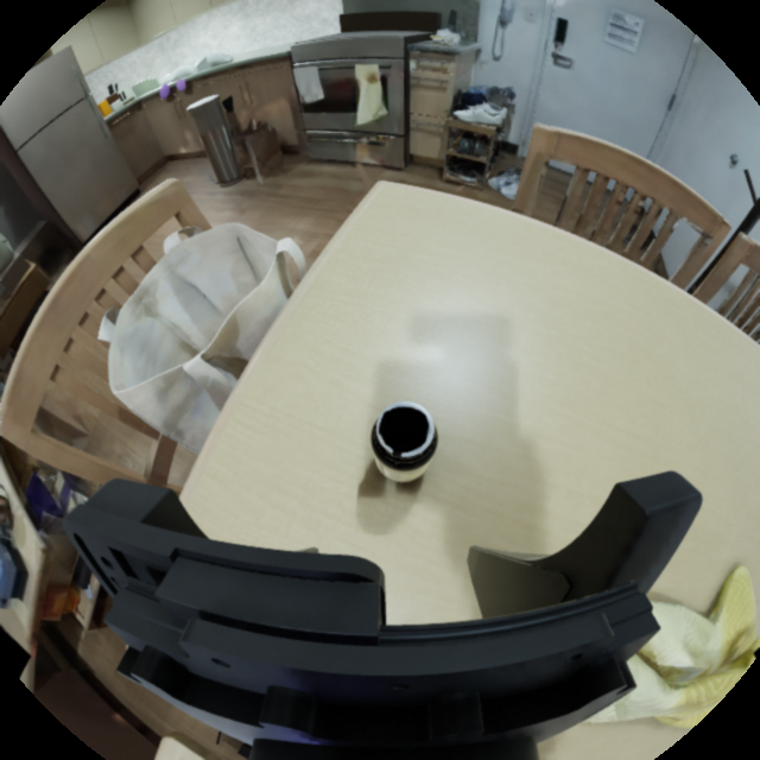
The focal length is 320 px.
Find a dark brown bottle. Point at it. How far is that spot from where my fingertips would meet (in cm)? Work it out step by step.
Where the fingertips would meet: at (394, 556), depth ≈ 14.2 cm
Dark brown bottle: at (412, 447), depth ≈ 27.6 cm
Ahead = object depth - fingertip depth = 27.6 - 14.2 = 13.4 cm
Right of the fingertips ≈ 2.2 cm
Down from the fingertips ≈ -2.8 cm
Total distance = √(ahead² + right² + down²) = √(13.4² + 2.2² + (-2.8)²) = 13.9 cm
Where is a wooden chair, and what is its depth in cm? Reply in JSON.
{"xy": [587, 160], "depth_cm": 42.0}
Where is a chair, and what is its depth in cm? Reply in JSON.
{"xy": [137, 225], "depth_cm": 35.4}
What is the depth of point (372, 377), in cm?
31.2
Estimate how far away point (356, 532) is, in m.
0.251
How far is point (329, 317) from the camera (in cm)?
34.4
